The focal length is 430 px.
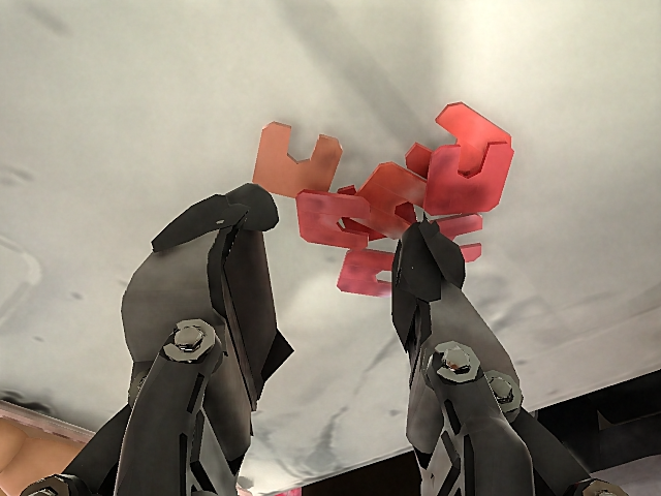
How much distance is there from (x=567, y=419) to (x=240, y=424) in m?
0.55

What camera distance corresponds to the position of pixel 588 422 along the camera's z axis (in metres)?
0.57

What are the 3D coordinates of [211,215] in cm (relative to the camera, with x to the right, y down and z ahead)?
(-2.5, -0.7, 9.1)

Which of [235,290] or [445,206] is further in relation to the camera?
[445,206]

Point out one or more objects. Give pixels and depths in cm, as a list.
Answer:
- baking tray (9,413): 22.6 cm
- red bread tag (388,183): 12.4 cm

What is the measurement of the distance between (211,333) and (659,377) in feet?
2.02

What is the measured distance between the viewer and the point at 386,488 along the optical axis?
3.778ft

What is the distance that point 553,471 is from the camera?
0.254ft

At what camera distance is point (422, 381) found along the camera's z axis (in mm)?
84

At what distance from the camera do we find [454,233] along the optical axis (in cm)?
13.9

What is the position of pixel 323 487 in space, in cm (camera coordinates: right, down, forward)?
(-2.1, 73.9, 131.5)

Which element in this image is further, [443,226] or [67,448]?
[67,448]

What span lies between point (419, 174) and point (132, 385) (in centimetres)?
9.1

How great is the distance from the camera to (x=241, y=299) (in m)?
0.10

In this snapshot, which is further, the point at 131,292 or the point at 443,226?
the point at 443,226

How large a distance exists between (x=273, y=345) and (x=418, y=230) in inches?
2.11

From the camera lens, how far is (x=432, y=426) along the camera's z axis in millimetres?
89

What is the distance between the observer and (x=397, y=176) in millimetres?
123
